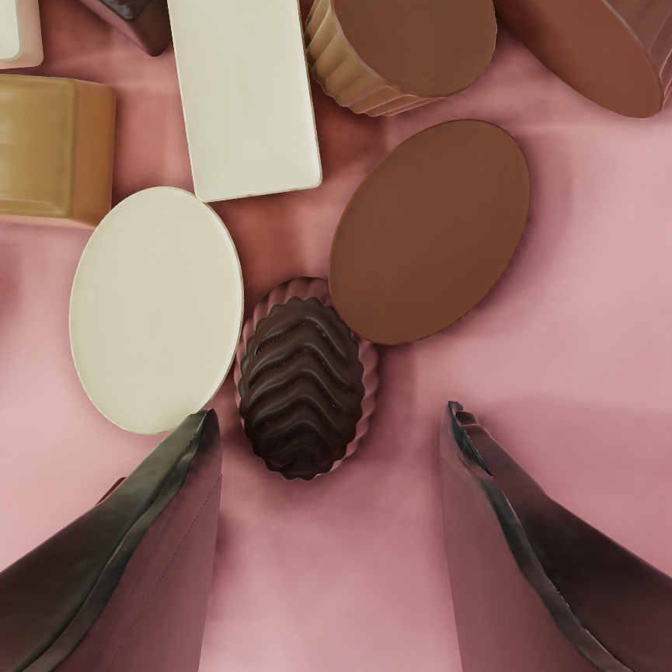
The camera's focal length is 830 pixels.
What's the depth to the white rectangular chocolate at (241, 15) (cm)? Leave out the unit.
Answer: 13.2
Which one is farther, camera-wise: the brown oval chocolate at (621, 62) or the surface at (67, 427)?
Answer: surface at (67, 427)
Could you estimate how far the brown round chocolate at (427, 1) is from the camera (cm)? Leave out the unit.
Answer: 12.5
How far away from the viewer does the white oval chocolate at (174, 315) sit (cm)? Leave out the unit.
Answer: 14.0
Is it the case that the surface at (155, 662) lies farther from the camera than the surface at (95, 301)?
Answer: nope
which of the surface at (480, 16) and the surface at (551, 627) does the camera see from farther away
Answer: surface at (480, 16)
